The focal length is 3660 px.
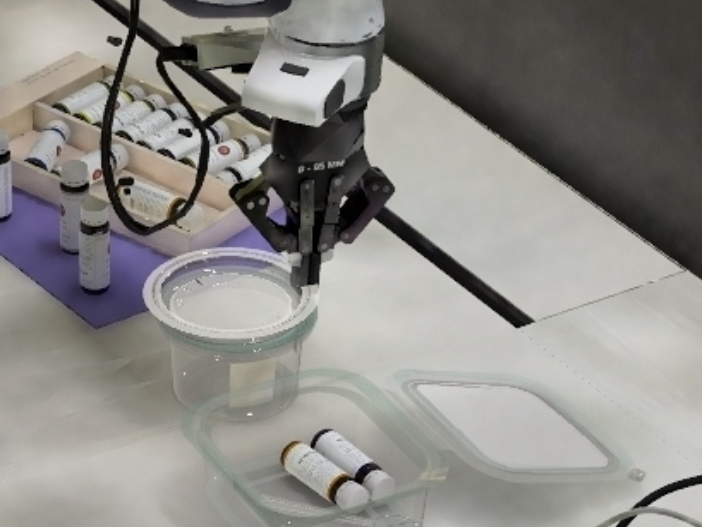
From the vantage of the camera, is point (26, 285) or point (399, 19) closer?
point (26, 285)

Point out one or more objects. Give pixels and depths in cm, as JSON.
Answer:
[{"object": "round lid", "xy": [242, 299], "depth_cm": 279.1}]

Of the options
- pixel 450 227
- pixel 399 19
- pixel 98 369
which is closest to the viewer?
pixel 98 369

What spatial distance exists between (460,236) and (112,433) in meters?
0.411

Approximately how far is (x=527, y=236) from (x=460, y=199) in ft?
0.258

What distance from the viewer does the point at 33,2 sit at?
3.379m

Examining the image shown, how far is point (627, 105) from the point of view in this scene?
10.050 feet

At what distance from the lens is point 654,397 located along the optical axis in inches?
111.61

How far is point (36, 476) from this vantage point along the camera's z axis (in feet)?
8.911

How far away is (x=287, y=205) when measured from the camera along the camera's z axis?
2755 millimetres

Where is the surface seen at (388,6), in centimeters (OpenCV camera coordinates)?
(3.4, -23.5, 334.0)

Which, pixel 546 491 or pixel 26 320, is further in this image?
pixel 26 320

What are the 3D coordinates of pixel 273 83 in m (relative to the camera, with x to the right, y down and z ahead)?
(-0.056, -0.130, 2.643)

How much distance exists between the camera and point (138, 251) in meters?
2.997

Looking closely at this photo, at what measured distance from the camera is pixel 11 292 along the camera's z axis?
9.642 feet

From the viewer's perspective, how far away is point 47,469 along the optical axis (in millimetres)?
2724

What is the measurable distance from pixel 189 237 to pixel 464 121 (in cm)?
34.9

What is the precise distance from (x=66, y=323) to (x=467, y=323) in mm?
320
